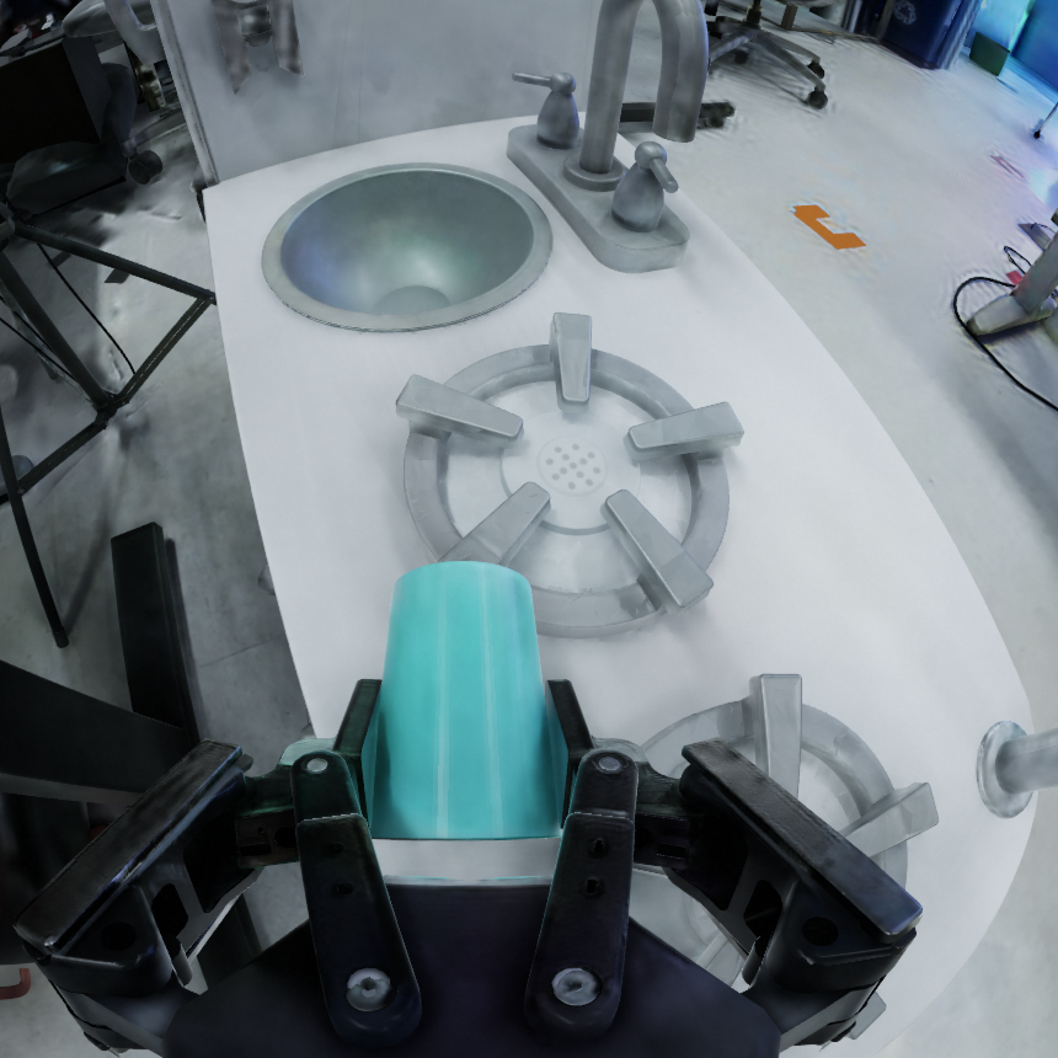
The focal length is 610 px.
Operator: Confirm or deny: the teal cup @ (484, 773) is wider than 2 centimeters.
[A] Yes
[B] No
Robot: A
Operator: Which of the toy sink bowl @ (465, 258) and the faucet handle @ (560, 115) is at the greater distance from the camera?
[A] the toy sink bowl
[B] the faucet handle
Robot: A
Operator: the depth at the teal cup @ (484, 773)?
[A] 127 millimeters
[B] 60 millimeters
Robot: A
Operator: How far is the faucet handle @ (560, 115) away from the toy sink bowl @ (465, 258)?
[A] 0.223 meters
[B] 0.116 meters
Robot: B
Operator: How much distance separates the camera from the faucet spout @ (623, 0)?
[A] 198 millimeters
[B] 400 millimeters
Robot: A
